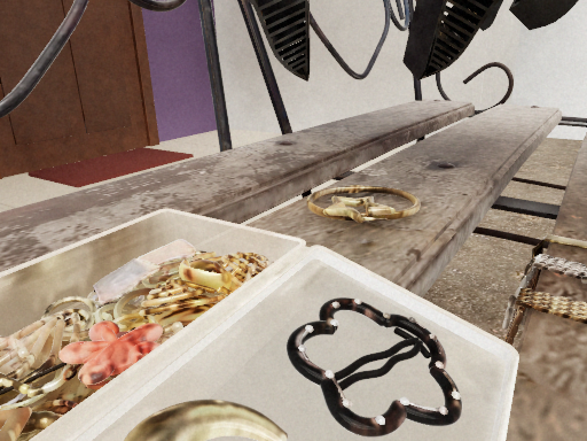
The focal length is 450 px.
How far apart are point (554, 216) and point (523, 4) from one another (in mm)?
153

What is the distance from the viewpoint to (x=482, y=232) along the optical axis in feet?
2.830

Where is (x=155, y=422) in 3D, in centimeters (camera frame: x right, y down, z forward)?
(-2.6, 3.8, 8.6)

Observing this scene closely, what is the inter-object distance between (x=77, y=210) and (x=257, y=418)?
22.1cm

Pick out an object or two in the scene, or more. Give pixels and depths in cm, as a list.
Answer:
- pale folded sheet [130, 280]: 14.5 cm
- black flower clip [452, 395]: 11.3 cm
- gold bangle [386, 190]: 29.9 cm

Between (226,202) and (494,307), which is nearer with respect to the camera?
(226,202)

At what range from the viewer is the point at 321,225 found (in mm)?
250

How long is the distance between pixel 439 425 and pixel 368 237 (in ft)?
0.442

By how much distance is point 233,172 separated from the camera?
0.354 m

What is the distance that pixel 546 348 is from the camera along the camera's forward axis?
14.8cm

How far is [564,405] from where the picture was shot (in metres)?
0.125

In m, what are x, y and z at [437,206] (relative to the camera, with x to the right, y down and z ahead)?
(0.090, -0.009, 0.281)

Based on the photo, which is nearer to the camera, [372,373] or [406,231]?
[372,373]

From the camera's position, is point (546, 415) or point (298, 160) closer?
point (546, 415)

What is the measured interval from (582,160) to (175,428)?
0.426m

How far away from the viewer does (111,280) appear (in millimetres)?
149

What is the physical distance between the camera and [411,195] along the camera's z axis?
28.5 centimetres

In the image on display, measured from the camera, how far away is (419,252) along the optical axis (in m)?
0.220
